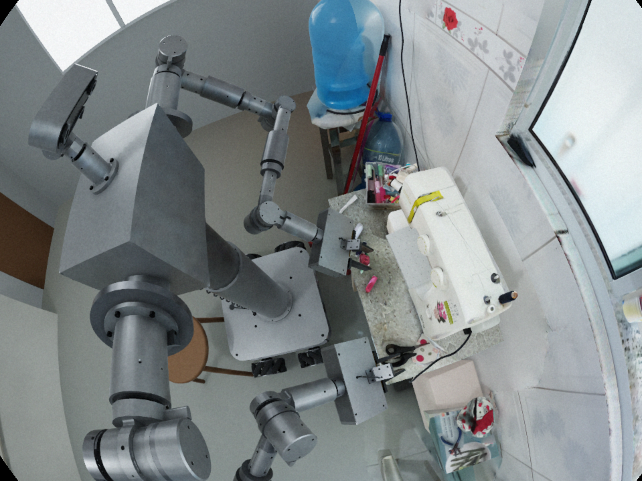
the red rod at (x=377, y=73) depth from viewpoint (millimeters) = 848
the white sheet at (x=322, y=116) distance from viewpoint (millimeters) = 1039
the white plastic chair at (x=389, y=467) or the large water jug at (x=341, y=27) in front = large water jug
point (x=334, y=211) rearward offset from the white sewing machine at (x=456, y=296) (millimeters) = 197
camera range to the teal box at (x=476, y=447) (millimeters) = 678
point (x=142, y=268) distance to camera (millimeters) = 338
